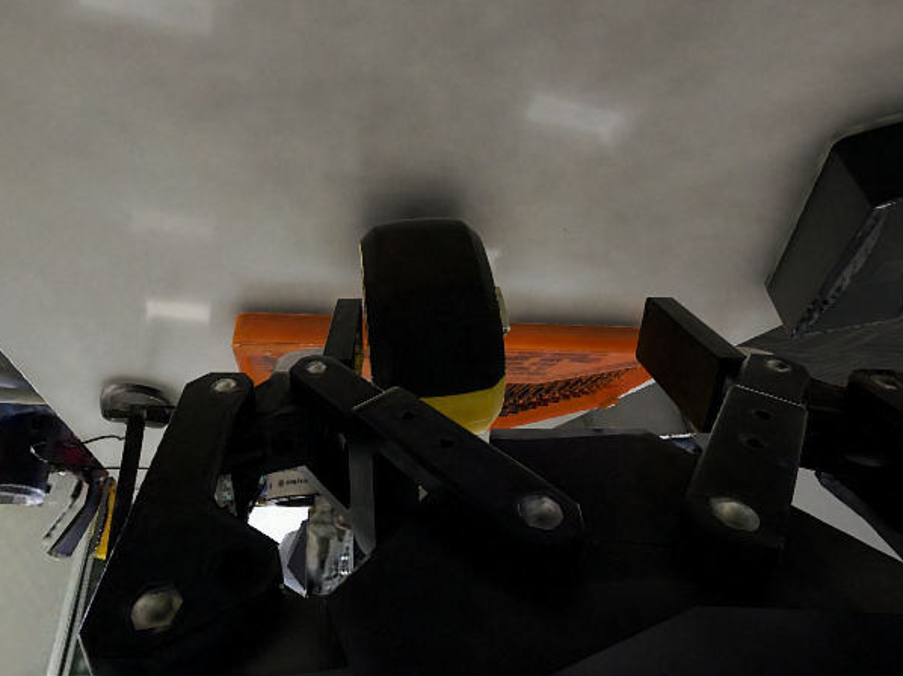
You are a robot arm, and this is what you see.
In this image, the depth of the black stand @ (123, 495) is roughly 13.8 in.
The spot at pixel (764, 301) lies to the gripper's right.
For alignment with the black stand @ (123, 495), the direction of travel is left.
The sideways and vertical offset from the gripper's axis to the spot at pixel (209, 337) is 5.5 in to the left and 2.8 in down.
To center on the spot at pixel (95, 355), the arm must translate left.
According to the wrist camera, the black stand @ (123, 495) sits relative to the claw's center line at 7.7 in down.
